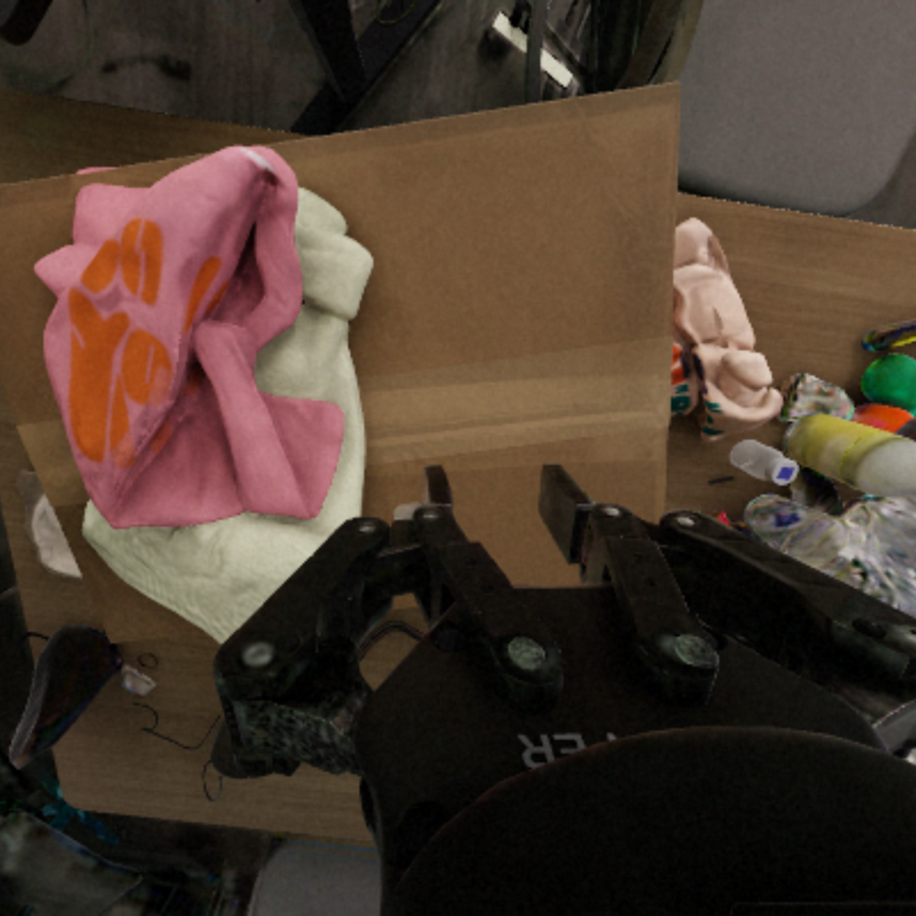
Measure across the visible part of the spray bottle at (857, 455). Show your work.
Real size ≈ 6.9 cm
Edges: (848, 485), (868, 426)
Size in pixels = √((868 - 848)² + (485 - 426)²) = 62 px
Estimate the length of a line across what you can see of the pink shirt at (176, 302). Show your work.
Real size ≈ 18.7 cm
Edges: (153, 183), (220, 519)
Size in pixels = √((220 - 153)² + (519 - 183)²) = 343 px
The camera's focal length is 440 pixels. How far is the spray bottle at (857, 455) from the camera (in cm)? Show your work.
Distance from the camera = focal length · real size / size in pixels = 440 · 6.9 / 62 = 49.0 cm
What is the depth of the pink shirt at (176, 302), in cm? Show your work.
Distance from the camera = focal length · real size / size in pixels = 440 · 18.7 / 343 = 24.0 cm
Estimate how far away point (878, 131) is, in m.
0.588
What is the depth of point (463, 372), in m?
0.300
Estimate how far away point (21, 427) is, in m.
0.319
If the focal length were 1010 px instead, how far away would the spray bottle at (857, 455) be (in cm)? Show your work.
Distance from the camera = focal length · real size / size in pixels = 1010 · 6.9 / 62 = 112.4 cm
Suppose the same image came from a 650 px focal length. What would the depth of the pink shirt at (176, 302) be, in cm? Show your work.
Distance from the camera = focal length · real size / size in pixels = 650 · 18.7 / 343 = 35.4 cm
